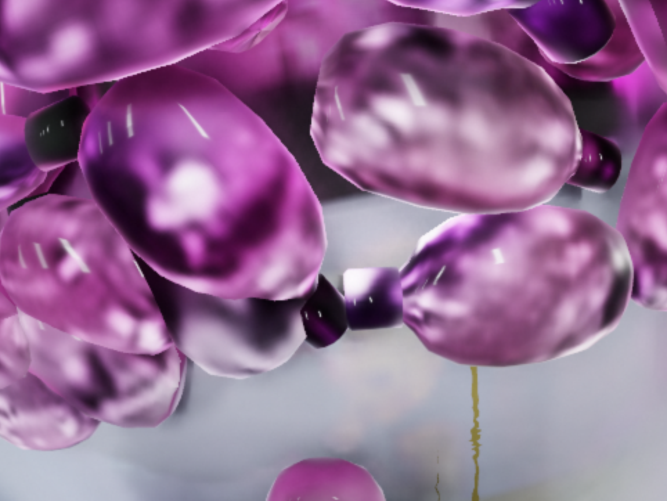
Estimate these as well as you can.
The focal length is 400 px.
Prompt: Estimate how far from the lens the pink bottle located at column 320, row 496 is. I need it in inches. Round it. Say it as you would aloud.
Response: Four inches.

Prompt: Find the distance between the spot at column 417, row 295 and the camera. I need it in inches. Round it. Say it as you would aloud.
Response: Three inches.

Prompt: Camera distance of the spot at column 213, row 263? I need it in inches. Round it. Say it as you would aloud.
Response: Three inches.

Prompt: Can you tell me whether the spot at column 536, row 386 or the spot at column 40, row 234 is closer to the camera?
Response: The spot at column 40, row 234.

